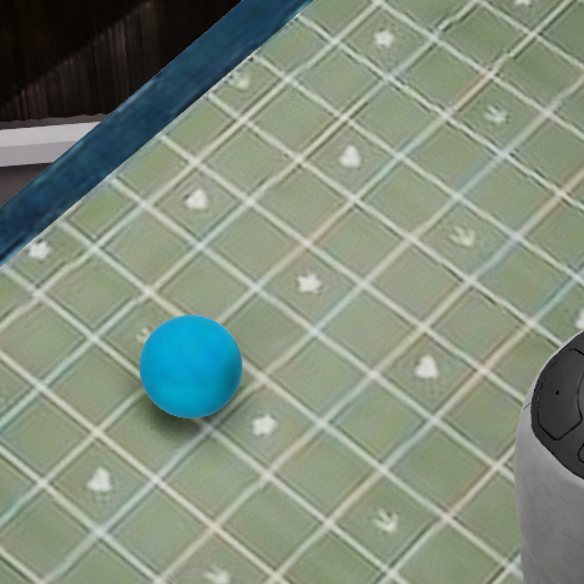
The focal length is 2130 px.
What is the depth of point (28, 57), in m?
2.209
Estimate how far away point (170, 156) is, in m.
1.439
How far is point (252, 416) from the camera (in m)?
1.321
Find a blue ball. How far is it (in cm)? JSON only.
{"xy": [196, 355], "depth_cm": 127.6}
